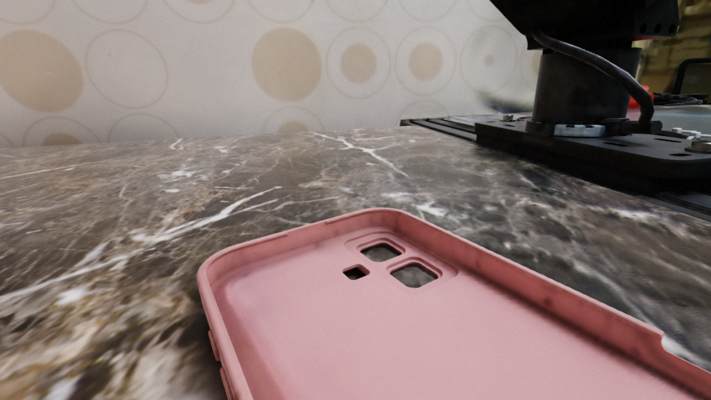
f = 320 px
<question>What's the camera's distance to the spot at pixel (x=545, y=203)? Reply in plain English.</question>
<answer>The range from the camera to the spot at pixel (x=545, y=203) is 163 mm.</answer>
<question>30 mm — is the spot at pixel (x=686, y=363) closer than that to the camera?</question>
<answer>Nope.</answer>
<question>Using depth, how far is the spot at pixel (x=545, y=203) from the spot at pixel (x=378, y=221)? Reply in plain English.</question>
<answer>The spot at pixel (x=545, y=203) and the spot at pixel (x=378, y=221) sit about 95 mm from each other.</answer>
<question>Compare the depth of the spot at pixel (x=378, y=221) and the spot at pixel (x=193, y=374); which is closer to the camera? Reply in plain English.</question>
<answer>Between the spot at pixel (x=378, y=221) and the spot at pixel (x=193, y=374), the lens is nearest to the spot at pixel (x=193, y=374).</answer>
